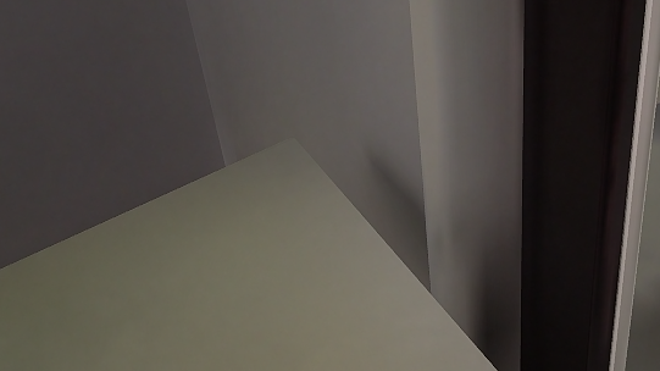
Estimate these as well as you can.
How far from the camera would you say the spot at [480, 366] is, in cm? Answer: Estimated at 63.5 centimetres.
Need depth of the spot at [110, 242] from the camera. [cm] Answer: 75.2 centimetres or so.
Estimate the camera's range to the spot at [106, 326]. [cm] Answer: The depth is 69.2 centimetres.
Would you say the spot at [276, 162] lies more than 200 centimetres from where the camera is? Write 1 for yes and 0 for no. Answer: 0
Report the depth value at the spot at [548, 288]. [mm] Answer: Its depth is about 989 millimetres.
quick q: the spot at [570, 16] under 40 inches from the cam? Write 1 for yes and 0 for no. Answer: 1
